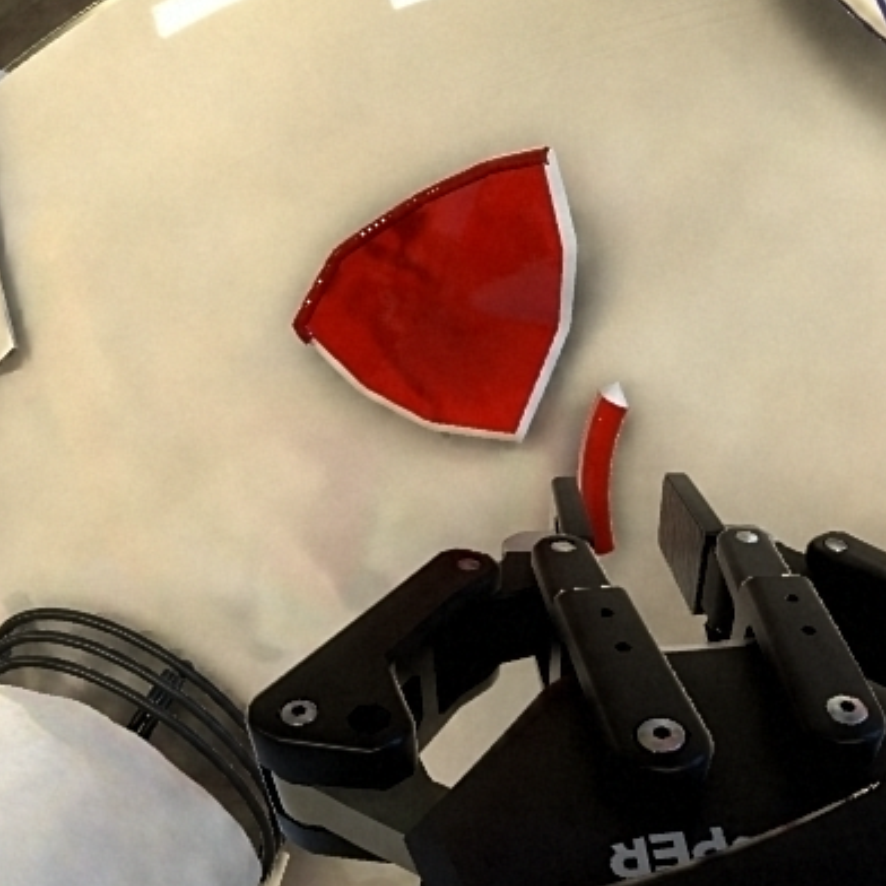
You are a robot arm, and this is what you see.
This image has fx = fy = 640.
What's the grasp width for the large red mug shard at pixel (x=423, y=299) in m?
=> 0.065
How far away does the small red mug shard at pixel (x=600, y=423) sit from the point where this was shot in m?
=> 0.187
